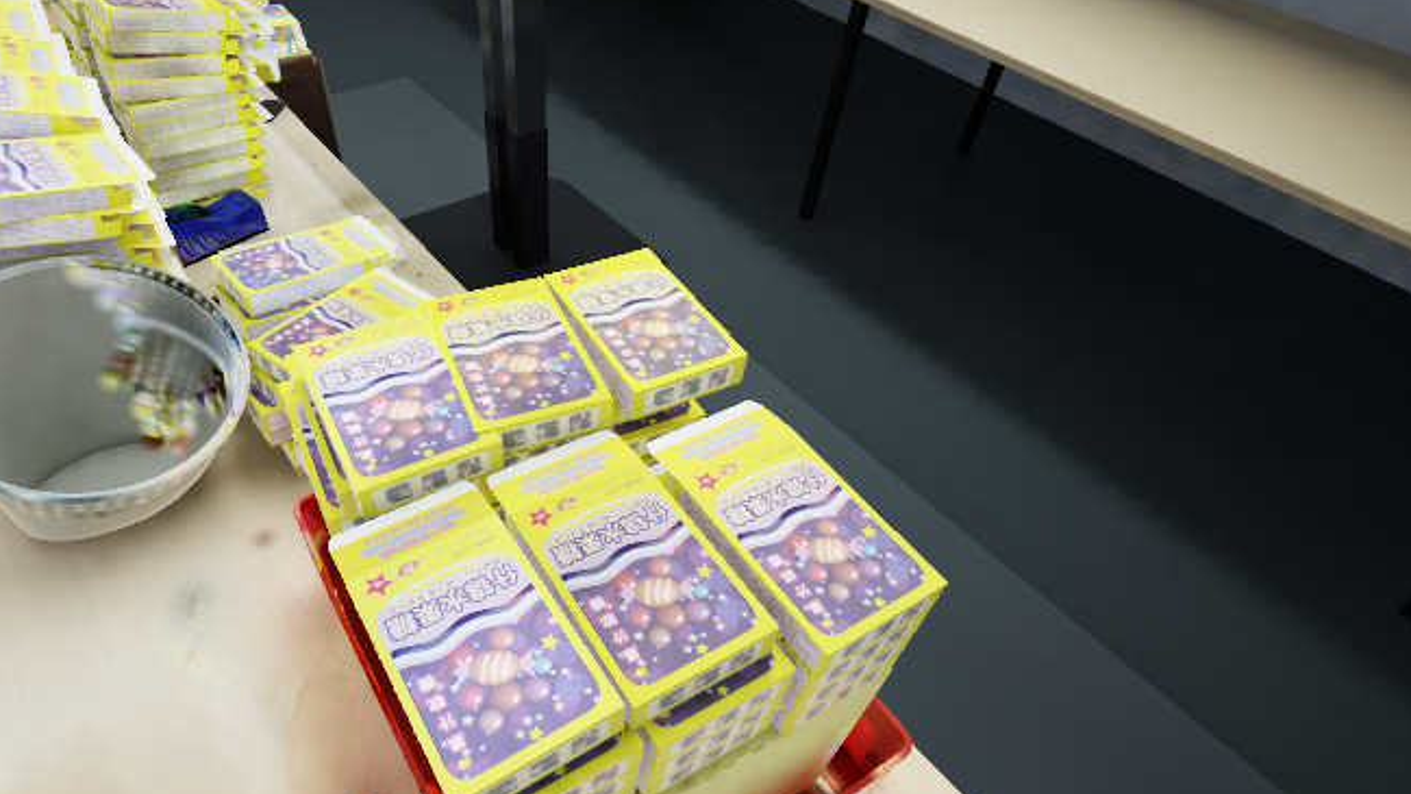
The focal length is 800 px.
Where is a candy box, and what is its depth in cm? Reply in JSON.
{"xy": [159, 18], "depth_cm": 105.6}
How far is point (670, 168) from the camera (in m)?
2.890
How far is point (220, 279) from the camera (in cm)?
93.7
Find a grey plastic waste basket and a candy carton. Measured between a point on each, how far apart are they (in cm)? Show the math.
Grey plastic waste basket: at (101, 373), depth ≈ 87.8 cm
Candy carton: at (490, 686), depth ≈ 41.7 cm
Gap across the image ≈ 55.3 cm
Depth gap = 87.8 - 41.7 = 46.1 cm
Distance = sqrt(gap across the image^2 + depth gap^2) = sqrt(55.3^2 + 46.1^2) = 72.0 cm
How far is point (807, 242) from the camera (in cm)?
263.0
